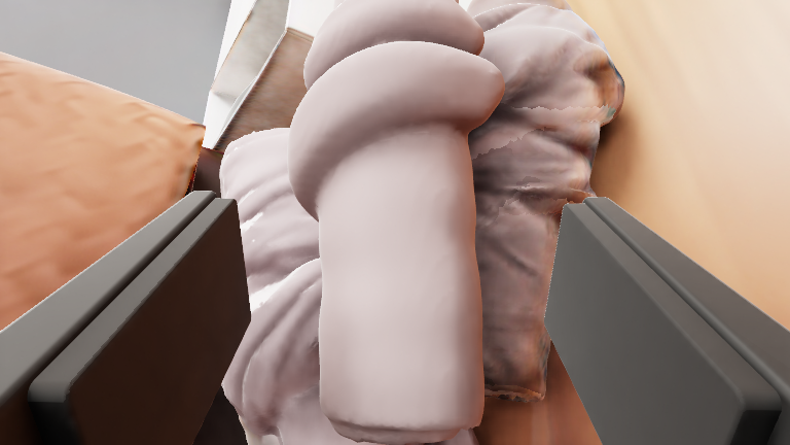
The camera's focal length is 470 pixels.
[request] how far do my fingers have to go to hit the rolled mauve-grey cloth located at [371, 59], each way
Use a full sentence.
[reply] Along the gripper's own axes, the rolled mauve-grey cloth located at [371, 59] is offset from the fingertips by 5 mm left, 30 mm up and 16 mm forward.
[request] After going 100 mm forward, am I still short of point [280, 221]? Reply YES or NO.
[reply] NO
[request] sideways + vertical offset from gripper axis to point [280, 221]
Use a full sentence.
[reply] In the tool frame, pointing the fingers straight at point [280, 221] calls for a shift of 31 mm left and 13 mm down.
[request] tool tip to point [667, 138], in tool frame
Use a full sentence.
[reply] For the tool tip to get to point [667, 138], move it 65 mm right, 10 mm up and 45 mm forward.
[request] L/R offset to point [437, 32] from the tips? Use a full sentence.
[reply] With respect to the gripper tips, the lateral displacement of point [437, 32] is 7 mm right.
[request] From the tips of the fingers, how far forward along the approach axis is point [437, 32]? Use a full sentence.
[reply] Along the tool axis, point [437, 32] sits beyond the tool tip by 28 mm.
